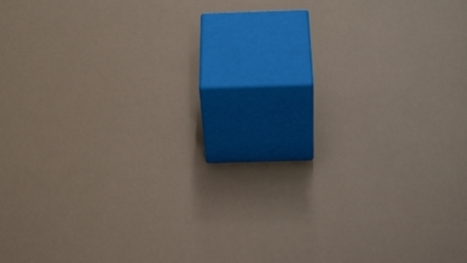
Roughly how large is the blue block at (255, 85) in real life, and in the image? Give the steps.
True size ≈ 6.9 cm
Endpoints: (254, 12), (258, 162)
Size in the image = √((258 − 254)² + (162 − 12)²) = 150 px
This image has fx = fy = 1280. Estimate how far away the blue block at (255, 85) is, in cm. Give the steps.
Depth = focal length × true size / size in the image = 1280 × 6.9 / 150 = 58.9 cm
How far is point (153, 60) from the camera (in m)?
0.650
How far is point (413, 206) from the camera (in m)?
0.570
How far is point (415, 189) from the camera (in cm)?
57.7
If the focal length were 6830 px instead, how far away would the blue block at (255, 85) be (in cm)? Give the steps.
Depth = focal length × true size / size in the image = 6830 × 6.9 / 150 = 314.2 cm
